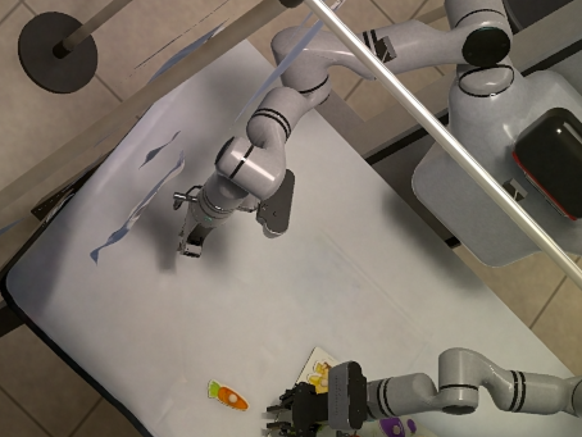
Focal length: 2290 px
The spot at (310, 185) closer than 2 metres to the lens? no
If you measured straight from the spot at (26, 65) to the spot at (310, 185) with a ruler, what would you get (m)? 0.87 metres
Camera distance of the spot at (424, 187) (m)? 3.42 metres
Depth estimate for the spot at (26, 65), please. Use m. 4.24 metres
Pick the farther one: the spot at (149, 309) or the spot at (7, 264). the spot at (7, 264)
